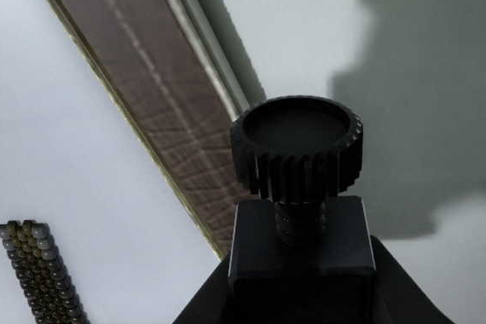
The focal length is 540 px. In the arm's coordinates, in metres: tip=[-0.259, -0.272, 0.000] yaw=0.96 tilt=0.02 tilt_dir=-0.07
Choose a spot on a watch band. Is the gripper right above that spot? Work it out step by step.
Watch band: at (43, 283)
Going straight down, the gripper lands at: (300, 162)
Offset right in the image ≈ -0.078 m
Offset up in the image ≈ -0.037 m
Image right, in the arm's axes = (cos(yaw), sin(yaw)) = (cos(0.96), sin(0.96)) = (0.574, 0.819)
Image up, in the arm's axes = (-sin(yaw), cos(yaw)) = (-0.819, 0.574)
Move = offset right × image right + offset up × image up = -0.078 × (0.574, 0.819) + (-0.037) × (-0.819, 0.574) = (-0.014, -0.085) m
Target = tip + move = (-0.259, -0.272) + (-0.014, -0.085) = (-0.273, -0.357) m
Distance to move = √((-0.014)² + (-0.085)²) = 0.086 m
Lined up (within 0.02 m)? 0.086 ≥ 0.02, so no
